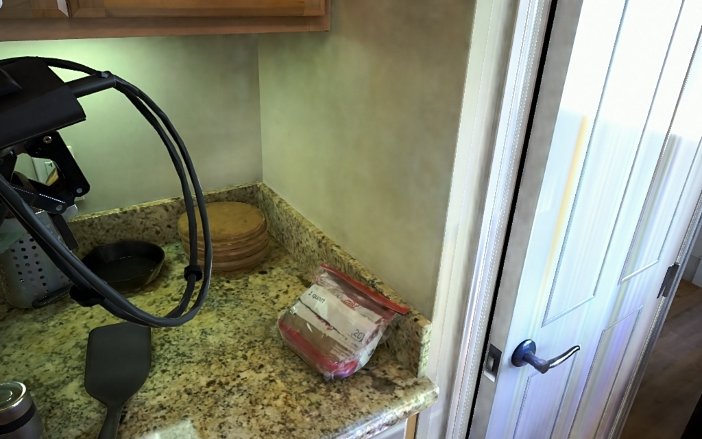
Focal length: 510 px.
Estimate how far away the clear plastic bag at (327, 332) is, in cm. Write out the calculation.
True span ≈ 15.8 cm
Edges: (305, 362), (365, 284)
Apparent span = √((365 − 305)² + (362 − 284)²) = 98 px
Depth = focal length × true span ÷ apparent span = 510 × 15.8 ÷ 98 = 82.2 cm
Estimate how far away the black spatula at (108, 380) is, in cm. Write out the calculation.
True span ≈ 9.0 cm
Edges: (84, 380), (146, 380)
Apparent span = 146 − 84 = 62 px
Depth = focal length × true span ÷ apparent span = 510 × 9.0 ÷ 62 = 74.0 cm
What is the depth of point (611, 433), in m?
1.455
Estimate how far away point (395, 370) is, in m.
0.815
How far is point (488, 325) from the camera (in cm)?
107.0
